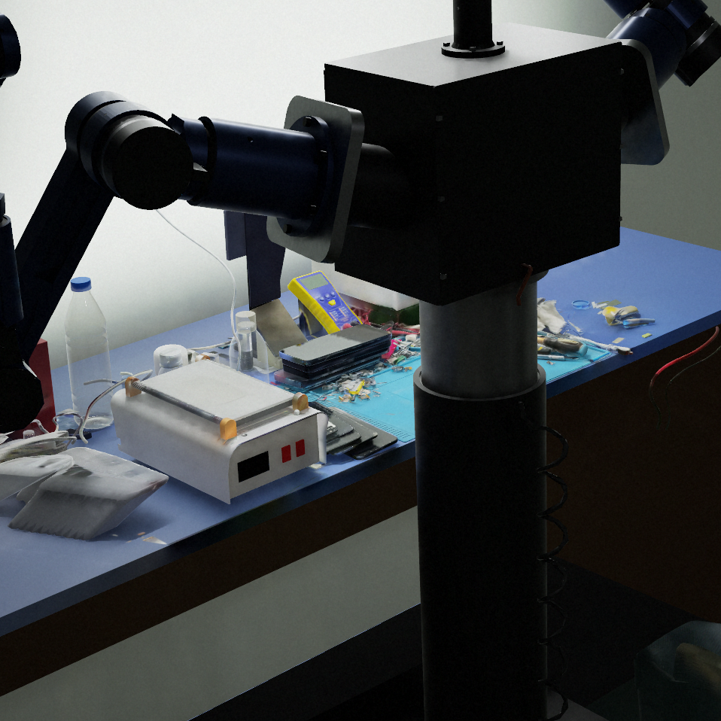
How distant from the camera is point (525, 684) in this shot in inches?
87.37

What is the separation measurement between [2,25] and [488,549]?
2.797 ft

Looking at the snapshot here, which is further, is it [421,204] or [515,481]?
[515,481]

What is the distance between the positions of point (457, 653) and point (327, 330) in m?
0.801

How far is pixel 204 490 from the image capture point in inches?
92.78

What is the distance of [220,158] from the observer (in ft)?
5.933

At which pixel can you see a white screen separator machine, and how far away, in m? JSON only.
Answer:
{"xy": [157, 418], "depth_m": 2.399}

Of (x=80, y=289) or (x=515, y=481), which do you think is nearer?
(x=515, y=481)

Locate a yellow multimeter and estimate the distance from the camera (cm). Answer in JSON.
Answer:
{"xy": [315, 302], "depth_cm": 286.7}

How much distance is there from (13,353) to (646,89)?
2.677 ft

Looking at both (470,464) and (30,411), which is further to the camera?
(470,464)

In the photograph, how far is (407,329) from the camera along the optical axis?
2.886 m

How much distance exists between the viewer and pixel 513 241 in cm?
198.0

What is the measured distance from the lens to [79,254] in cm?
187.6

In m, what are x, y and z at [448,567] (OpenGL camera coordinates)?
(0.107, -0.251, -2.158)

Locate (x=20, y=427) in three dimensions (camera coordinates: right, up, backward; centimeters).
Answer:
(-35.1, -6.9, -184.3)

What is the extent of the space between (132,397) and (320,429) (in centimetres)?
26.8

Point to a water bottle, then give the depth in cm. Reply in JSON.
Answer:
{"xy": [85, 358], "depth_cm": 255.0}

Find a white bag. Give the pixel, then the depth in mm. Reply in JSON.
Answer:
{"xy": [22, 470], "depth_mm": 2345}

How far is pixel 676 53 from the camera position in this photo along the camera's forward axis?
87.68 inches

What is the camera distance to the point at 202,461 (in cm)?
233.9
